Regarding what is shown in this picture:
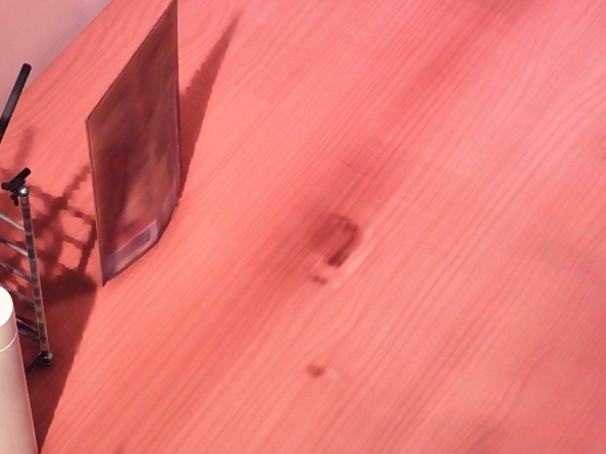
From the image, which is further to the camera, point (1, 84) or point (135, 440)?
point (1, 84)

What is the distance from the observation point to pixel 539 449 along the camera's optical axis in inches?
44.14

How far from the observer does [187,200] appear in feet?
3.981

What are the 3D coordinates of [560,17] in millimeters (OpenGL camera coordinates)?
(166, 135, -1305)

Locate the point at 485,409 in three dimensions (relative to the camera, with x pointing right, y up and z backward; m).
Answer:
(0.102, -0.102, -1.135)

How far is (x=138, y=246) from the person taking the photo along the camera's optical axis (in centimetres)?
117.7

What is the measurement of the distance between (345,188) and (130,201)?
0.149 meters

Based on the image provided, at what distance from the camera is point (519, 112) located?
4.129 ft

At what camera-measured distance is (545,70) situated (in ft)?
4.195

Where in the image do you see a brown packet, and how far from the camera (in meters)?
[144,156], 1.126 meters

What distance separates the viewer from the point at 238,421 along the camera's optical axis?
3.696 ft

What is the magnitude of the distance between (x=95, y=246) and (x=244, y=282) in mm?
91

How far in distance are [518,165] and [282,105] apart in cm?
15.1

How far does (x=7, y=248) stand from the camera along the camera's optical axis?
3.904 ft

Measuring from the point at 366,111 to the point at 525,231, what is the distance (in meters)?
0.129

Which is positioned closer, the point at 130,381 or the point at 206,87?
the point at 130,381

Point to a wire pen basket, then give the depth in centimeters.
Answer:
(23,192), 101.2 centimeters

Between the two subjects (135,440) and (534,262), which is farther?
(534,262)

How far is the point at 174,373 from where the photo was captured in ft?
3.751
